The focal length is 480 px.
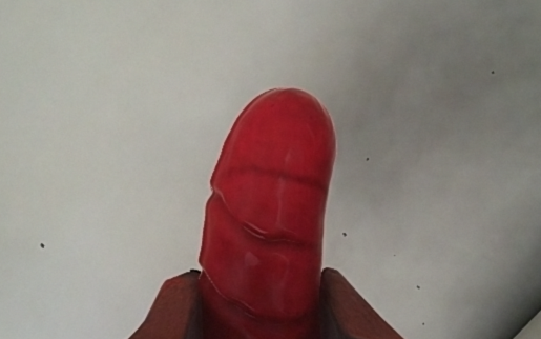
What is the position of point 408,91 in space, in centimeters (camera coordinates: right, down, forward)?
(5.6, -3.3, 20.1)

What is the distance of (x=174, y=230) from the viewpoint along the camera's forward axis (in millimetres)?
198

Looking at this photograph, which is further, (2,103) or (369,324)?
(2,103)

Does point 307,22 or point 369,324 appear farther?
point 307,22

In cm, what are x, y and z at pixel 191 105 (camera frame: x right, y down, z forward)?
(-3.4, -2.7, 19.9)

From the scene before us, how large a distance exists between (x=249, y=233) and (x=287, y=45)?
0.393ft

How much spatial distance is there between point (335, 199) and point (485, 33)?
0.09 meters

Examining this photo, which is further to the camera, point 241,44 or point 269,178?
point 241,44

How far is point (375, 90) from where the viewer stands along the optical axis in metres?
0.20

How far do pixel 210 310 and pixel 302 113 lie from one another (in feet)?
0.15

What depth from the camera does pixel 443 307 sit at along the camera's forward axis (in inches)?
7.86

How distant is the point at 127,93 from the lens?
0.653ft

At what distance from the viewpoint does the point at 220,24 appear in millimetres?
200

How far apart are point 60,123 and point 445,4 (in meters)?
0.17

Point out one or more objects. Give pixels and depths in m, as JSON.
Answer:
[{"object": "red sausage", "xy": [295, 160], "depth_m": 0.103}]

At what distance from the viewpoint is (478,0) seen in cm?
20.2

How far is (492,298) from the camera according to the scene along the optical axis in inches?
7.87

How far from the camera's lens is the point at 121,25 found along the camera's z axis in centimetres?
19.9
